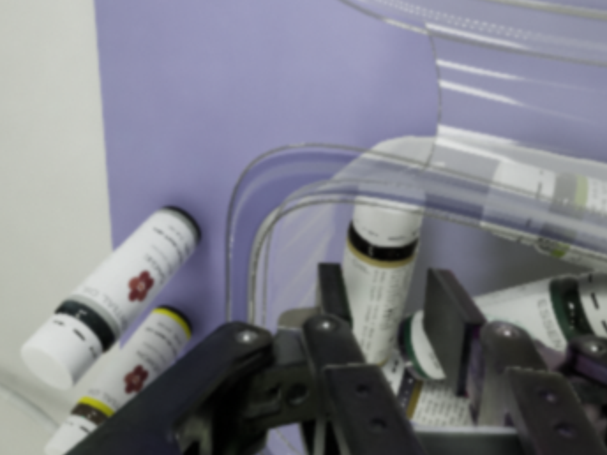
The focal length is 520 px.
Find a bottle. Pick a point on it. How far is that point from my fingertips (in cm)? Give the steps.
Where the fingertips would meet: at (381, 294), depth: about 17.0 cm
Bottle: at (115, 279), depth: about 18.6 cm
Ahead = object depth - fingertip depth = 18.6 - 17.0 = 1.6 cm
Right of the fingertips: about -9.3 cm
Down from the fingertips: about -0.1 cm
Straight-line distance = sqrt(ahead^2 + right^2 + down^2) = sqrt(1.6^2 + (-9.3)^2 + (-0.1)^2) = 9.4 cm
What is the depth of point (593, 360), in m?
0.114
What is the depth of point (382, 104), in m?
0.164
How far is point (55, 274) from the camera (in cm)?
29.5
